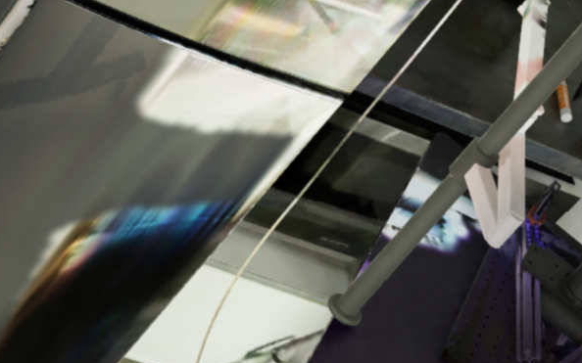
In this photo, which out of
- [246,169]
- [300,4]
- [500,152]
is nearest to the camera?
[500,152]

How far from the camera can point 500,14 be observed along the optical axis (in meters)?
4.057

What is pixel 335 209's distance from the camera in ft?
13.417

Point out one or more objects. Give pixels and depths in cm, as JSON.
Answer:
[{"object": "orange marker", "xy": [563, 99], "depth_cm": 394.7}]

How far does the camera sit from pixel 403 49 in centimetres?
378.4

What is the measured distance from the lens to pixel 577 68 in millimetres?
4086

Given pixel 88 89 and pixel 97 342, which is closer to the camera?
pixel 88 89

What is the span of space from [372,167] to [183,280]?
0.430 meters

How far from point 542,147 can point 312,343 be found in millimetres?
581

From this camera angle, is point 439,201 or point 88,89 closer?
point 439,201

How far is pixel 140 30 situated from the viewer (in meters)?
3.381

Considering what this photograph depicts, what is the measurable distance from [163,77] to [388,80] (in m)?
0.413

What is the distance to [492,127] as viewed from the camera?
3.005 meters

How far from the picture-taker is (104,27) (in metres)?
3.369

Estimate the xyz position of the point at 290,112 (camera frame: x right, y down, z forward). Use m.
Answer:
(-0.001, -0.103, 3.552)

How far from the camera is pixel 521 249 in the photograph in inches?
139.59

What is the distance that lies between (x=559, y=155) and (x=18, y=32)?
3.188 feet

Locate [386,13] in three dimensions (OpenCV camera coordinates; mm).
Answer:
(138, -243, 3441)
